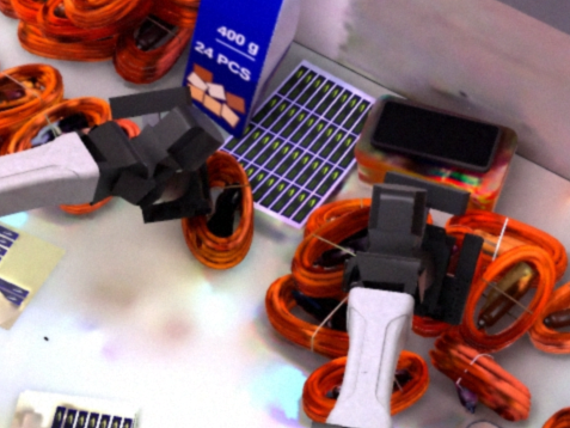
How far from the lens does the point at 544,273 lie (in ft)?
8.67

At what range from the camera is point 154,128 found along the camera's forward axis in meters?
2.51

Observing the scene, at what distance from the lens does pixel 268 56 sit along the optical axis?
2.71 m

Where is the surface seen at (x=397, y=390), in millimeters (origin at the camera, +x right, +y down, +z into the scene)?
(127, 199, 2603)

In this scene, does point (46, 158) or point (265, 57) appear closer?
point (46, 158)

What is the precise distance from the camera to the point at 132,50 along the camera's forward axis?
283.8 centimetres

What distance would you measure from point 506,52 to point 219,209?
38.5 centimetres

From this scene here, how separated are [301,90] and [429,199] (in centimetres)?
44.6

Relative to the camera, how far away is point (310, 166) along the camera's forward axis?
2806mm

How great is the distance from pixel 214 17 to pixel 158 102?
0.17 m

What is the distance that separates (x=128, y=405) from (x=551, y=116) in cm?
60.9

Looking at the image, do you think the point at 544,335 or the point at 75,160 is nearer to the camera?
the point at 75,160

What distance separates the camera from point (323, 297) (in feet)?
8.67

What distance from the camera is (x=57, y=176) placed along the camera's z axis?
2422mm

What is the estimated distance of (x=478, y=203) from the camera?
107.68 inches

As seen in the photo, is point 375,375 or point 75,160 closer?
point 375,375

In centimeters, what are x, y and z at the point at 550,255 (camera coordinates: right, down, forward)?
(30.5, 4.7, 265.3)
